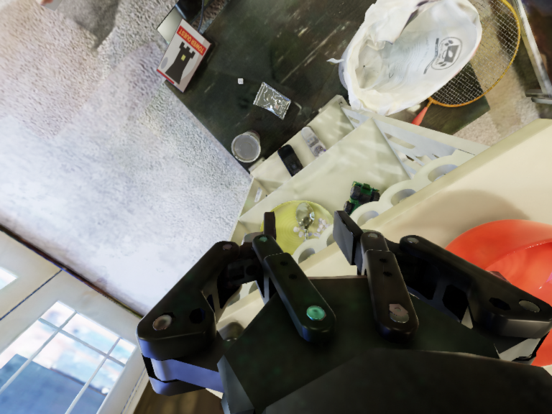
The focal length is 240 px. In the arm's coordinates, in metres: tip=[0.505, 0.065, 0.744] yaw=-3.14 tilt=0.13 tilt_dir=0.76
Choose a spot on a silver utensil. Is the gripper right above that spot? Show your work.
Silver utensil: at (307, 213)
Where the gripper would land: (290, 115)
Offset right in the image ≈ 0.040 m
Offset up in the image ≈ -0.177 m
Image right, in the arm's axes = (cos(yaw), sin(yaw)) = (cos(-3.14), sin(-3.14)) = (-1.000, -0.002)
Image up, in the arm's axes = (-sin(yaw), cos(yaw)) = (0.002, -1.000)
Move = offset right * image right + offset up * image up = 0.040 * (-1.000, -0.002) + (-0.177) * (0.002, -1.000) = (-0.040, 0.177) m
Target = tip + move = (0.505, 0.065) + (-0.040, 0.177) = (0.465, 0.242) m
Distance to move = sqrt((-0.040)^2 + 0.177^2) = 0.181 m
Lined up (within 0.02 m)? 0.181 >= 0.02, so no
